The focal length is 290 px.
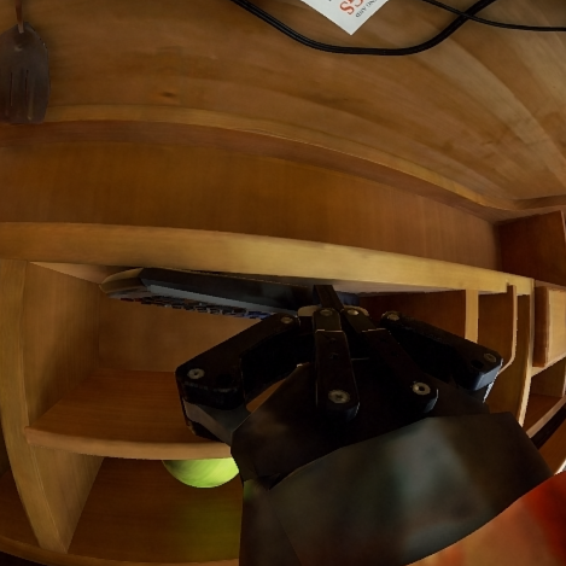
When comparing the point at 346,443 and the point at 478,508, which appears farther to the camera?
the point at 346,443

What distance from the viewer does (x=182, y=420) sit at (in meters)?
0.128

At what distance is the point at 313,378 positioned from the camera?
8.9 cm

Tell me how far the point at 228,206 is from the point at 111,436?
0.217 m

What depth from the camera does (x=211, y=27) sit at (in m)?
0.129

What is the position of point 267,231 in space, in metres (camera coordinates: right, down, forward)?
(-0.015, -0.050, 0.273)

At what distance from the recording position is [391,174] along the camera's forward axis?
1.002 ft

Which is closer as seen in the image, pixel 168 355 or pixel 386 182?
pixel 168 355

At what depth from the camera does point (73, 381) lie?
14.3 cm

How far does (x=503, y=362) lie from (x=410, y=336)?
0.171 meters

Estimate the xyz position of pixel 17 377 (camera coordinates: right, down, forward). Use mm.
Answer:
(-113, 41, 81)

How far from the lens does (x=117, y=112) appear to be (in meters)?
0.192

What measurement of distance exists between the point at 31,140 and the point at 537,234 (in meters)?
0.713

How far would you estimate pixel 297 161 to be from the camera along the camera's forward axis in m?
0.289

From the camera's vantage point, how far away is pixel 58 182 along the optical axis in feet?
0.667

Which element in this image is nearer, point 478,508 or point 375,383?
point 478,508

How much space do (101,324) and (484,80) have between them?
14.84 inches
